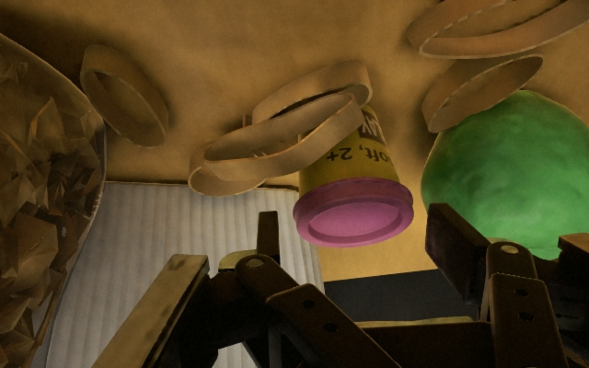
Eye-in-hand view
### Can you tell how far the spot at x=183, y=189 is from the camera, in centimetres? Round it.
24 cm

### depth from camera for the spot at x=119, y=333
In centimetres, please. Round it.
9 cm

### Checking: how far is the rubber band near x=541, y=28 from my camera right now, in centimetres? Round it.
15 cm

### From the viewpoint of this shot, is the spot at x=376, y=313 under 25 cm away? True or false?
false

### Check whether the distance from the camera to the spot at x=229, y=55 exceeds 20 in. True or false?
false

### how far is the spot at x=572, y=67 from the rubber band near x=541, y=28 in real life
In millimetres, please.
45 mm

